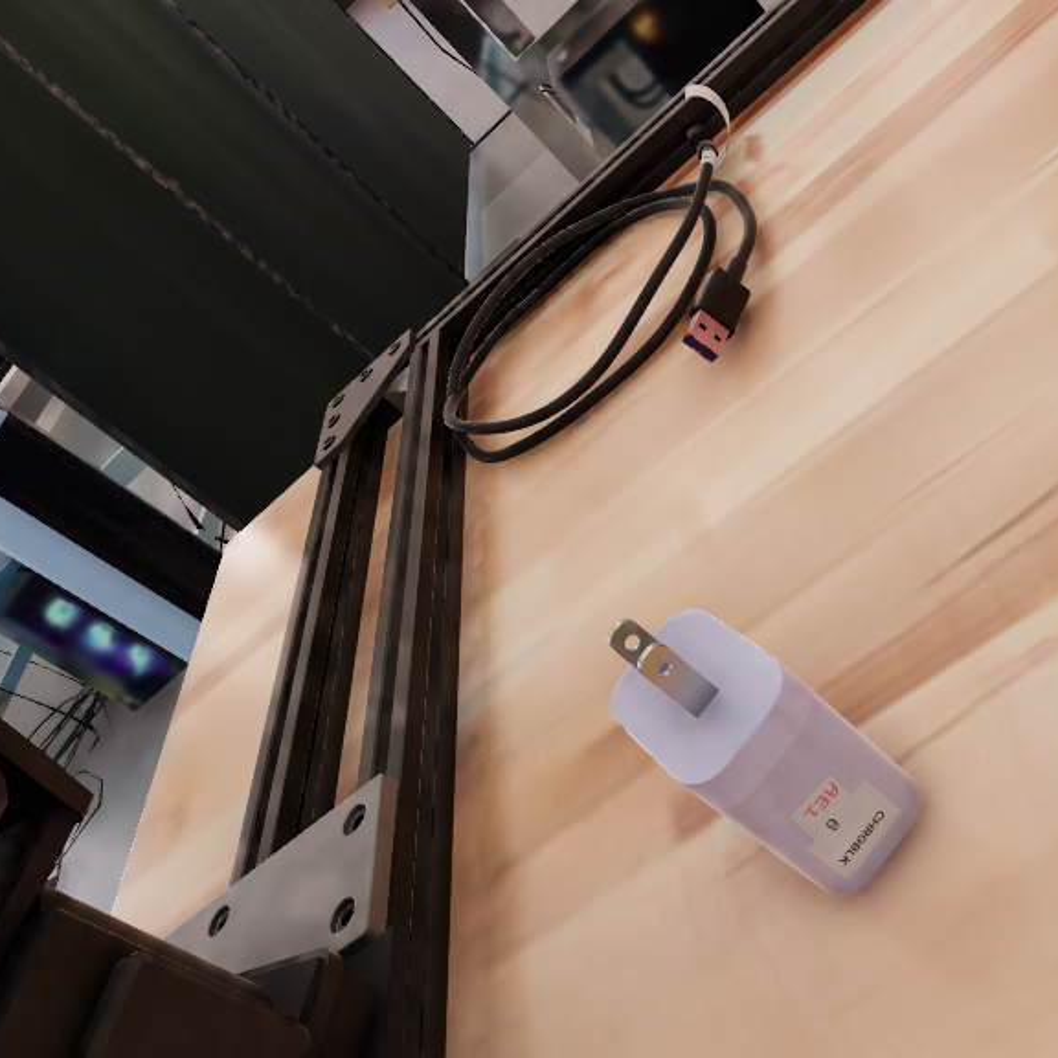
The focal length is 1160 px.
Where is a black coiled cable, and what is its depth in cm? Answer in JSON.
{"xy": [713, 327], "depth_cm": 36.5}
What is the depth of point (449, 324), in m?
0.536
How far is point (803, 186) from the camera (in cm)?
41.0
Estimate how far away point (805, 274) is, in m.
0.369
